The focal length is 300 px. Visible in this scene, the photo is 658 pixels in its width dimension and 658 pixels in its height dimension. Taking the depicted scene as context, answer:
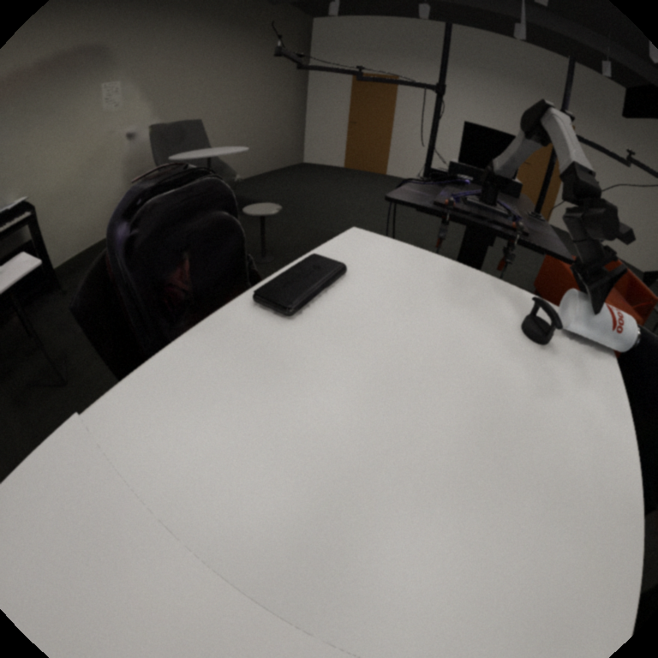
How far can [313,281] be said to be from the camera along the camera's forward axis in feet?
1.68

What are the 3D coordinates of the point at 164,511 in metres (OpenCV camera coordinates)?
(-0.159, 0.177, 0.221)

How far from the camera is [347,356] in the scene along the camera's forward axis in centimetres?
40.7

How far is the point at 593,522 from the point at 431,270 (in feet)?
1.89

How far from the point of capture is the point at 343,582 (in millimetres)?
192

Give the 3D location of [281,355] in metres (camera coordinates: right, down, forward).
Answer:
(-0.064, 0.037, 0.398)

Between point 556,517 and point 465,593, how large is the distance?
0.15 metres

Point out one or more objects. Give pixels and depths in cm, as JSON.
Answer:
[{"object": "desk", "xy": [440, 202], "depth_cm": 78.0}, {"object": "black bottle lid", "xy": [531, 330], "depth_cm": 46.5}, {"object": "white water bottle", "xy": [612, 326], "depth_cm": 43.1}, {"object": "black rectangular slab", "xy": [288, 289], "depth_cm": 48.7}]

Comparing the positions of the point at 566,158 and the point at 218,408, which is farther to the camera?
the point at 566,158

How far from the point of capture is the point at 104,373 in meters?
1.19

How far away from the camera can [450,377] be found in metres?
0.39

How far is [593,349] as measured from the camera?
0.47 m

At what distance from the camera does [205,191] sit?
1.497 feet

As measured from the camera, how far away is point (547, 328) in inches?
18.50

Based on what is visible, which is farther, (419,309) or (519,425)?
(419,309)

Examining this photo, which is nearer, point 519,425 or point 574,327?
point 519,425

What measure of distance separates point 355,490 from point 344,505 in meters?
0.02

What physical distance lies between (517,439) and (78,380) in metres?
1.72
